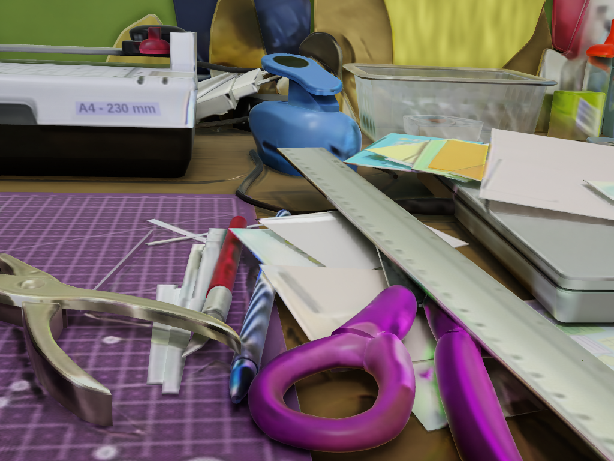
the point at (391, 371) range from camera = 8.0in
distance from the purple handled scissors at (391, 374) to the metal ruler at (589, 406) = 2.0in
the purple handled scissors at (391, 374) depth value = 7.9in
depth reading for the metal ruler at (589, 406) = 7.3in
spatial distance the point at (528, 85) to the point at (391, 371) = 17.3in
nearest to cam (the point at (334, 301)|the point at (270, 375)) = the point at (270, 375)
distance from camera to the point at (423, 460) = 7.4in
